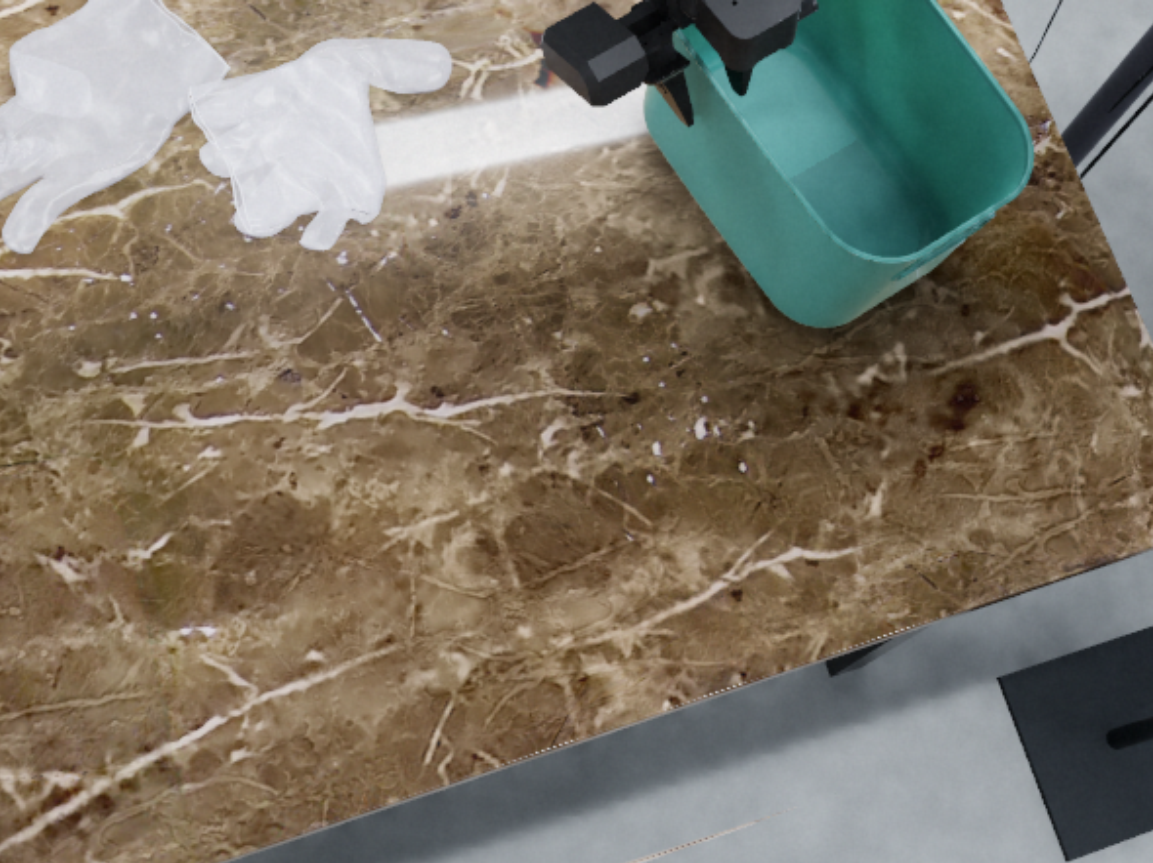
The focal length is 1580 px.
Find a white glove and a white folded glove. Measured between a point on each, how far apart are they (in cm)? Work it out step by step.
White glove: at (77, 102), depth ≈ 104.0 cm
White folded glove: at (321, 108), depth ≈ 106.3 cm
Gap in the image plane ≈ 15.5 cm
Depth gap = 106.3 − 104.0 = 2.3 cm
Total distance = √(gap in the image plane² + depth gap²) = √(15.5² + 2.3²) = 15.7 cm
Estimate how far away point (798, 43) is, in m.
1.168
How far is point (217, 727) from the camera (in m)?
0.952
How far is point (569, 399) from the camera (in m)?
1.058
